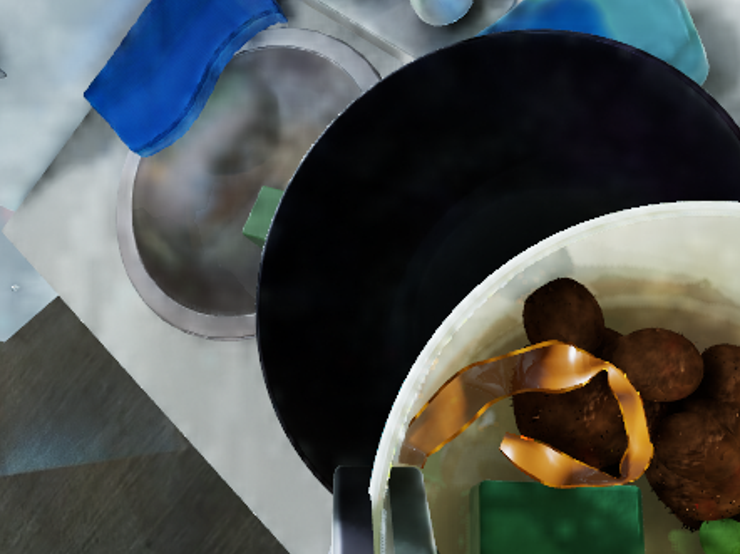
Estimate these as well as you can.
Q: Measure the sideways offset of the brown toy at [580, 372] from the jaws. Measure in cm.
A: Right: 4.0 cm.
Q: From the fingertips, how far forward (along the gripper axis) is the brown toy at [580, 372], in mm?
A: Approx. 20 mm.
